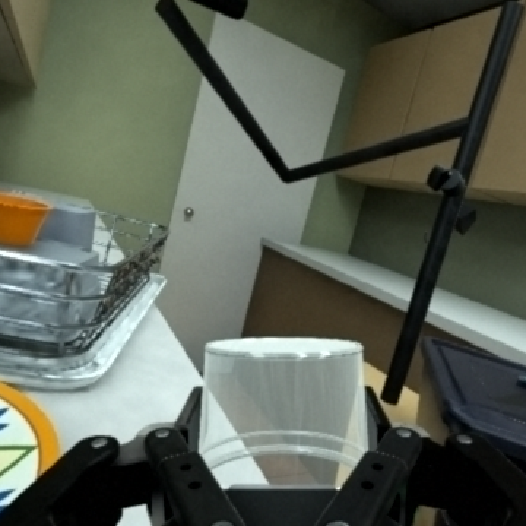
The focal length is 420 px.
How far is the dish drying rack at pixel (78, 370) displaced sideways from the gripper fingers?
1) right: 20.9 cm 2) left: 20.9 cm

2

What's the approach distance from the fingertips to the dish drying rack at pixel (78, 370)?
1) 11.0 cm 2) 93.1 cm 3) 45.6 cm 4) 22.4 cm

4

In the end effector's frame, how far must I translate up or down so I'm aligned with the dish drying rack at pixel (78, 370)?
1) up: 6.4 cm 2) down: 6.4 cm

2

